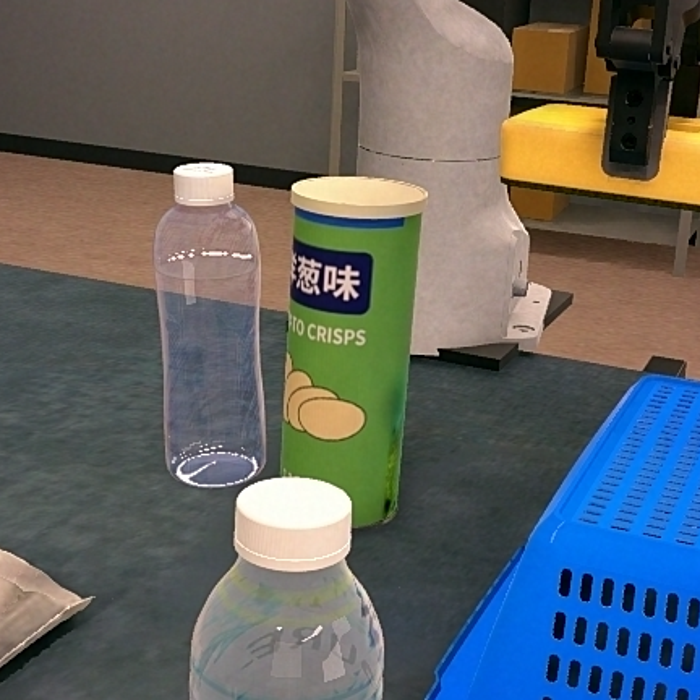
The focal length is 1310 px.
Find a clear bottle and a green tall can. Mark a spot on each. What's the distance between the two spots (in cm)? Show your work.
Clear bottle: pixel (209, 251), depth: about 67.9 cm
Green tall can: pixel (370, 264), depth: about 64.1 cm
Difference in the image plane: about 8.3 cm
Depth difference = 67.9 - 64.1 = 3.8 cm
Distance = sqrt(difference in the image plane^2 + depth difference^2) = sqrt(8.3^2 + 3.8^2) = 9.1 cm
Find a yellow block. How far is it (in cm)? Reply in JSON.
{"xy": [694, 156], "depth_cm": 48.8}
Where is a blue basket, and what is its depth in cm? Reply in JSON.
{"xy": [671, 556], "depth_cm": 46.4}
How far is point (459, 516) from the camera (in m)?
0.714
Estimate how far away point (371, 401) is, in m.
0.667
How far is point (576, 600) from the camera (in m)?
0.474
